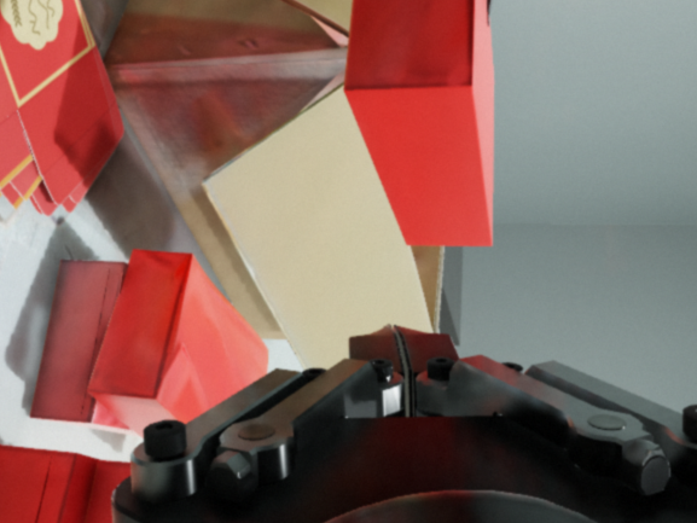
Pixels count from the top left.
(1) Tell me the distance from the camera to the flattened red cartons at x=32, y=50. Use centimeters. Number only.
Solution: 46.5
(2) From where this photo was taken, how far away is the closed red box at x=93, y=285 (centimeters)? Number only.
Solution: 50.9
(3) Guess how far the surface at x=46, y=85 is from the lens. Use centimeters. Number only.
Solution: 48.1
